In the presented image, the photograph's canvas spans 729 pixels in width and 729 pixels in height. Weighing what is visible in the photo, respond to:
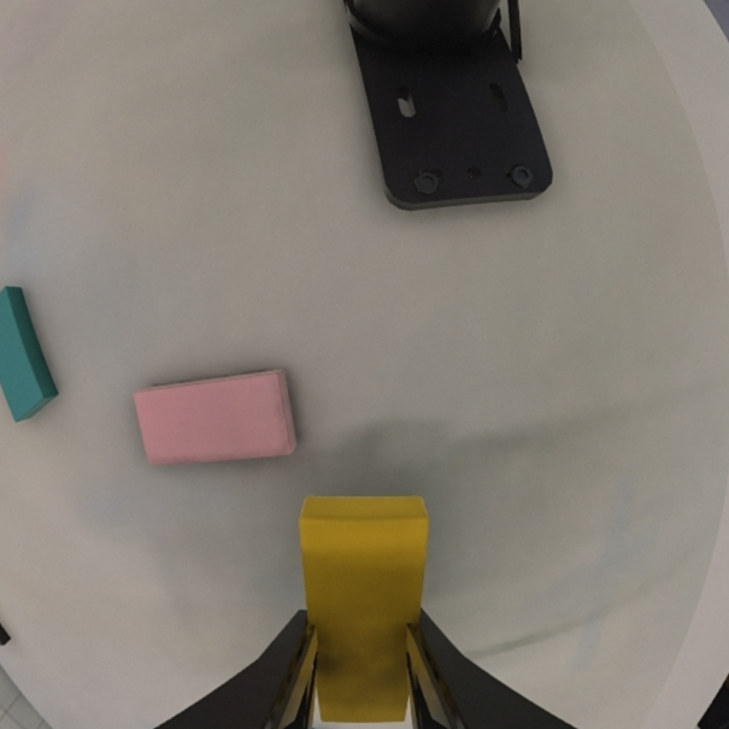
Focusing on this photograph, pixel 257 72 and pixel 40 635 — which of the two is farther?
pixel 40 635

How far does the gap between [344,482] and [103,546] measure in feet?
0.456

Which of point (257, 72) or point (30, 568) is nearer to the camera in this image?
point (257, 72)

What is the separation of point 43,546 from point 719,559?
442mm

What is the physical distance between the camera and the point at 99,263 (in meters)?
0.142

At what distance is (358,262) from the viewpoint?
0.470 ft

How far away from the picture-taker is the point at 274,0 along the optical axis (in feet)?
0.421

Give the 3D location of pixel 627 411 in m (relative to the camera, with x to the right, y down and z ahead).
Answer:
(0.122, 0.022, 0.150)

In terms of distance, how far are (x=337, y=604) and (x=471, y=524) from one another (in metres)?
0.086

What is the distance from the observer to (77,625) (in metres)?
0.163

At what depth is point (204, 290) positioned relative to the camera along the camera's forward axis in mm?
144

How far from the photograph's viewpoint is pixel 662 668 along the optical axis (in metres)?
0.174

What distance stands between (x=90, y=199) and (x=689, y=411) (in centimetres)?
31.7

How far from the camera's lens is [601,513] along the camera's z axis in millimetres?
155

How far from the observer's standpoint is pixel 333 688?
9.4 centimetres

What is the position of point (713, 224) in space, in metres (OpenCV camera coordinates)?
(0.194, -0.076, 0.141)

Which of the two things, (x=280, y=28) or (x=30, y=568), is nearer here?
(x=280, y=28)
